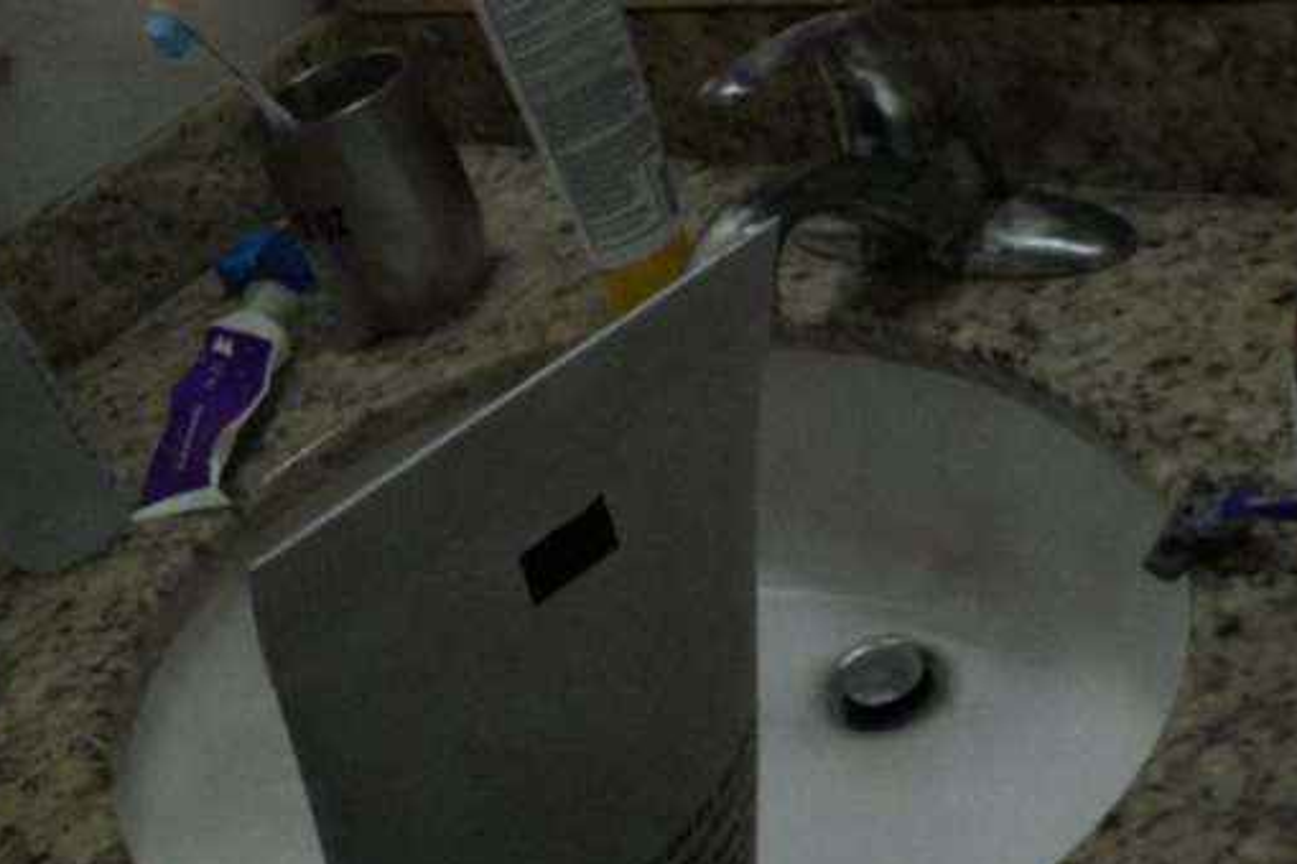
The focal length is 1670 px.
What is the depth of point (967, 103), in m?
0.636
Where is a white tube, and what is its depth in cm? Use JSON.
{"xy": [457, 689], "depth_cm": 12.2}
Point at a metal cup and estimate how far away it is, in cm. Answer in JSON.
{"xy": [350, 200], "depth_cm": 74.7}
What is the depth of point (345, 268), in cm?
77.1
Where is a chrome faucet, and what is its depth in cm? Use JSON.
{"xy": [895, 85], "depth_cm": 61.5}
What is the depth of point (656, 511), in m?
0.135
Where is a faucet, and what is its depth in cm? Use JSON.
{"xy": [865, 207], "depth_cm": 62.5}
